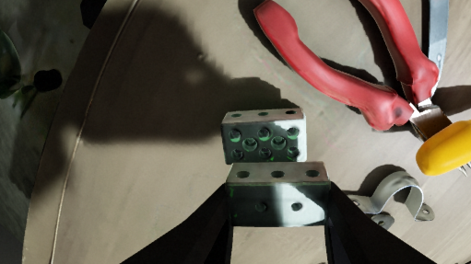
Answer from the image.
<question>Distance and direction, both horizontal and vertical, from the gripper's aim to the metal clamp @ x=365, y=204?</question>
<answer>right 2.2 inches, then down 1.8 inches</answer>
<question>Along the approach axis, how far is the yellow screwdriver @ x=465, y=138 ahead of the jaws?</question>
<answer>0.7 inches</answer>
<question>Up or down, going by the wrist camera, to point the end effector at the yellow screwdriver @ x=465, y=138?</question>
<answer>up</answer>
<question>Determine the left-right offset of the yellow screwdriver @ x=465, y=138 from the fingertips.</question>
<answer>right 3.7 inches</answer>
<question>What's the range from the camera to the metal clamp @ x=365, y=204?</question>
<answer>6.3 inches</answer>
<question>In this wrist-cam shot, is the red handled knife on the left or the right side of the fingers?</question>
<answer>right</answer>
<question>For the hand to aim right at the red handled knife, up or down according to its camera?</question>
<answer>up</answer>
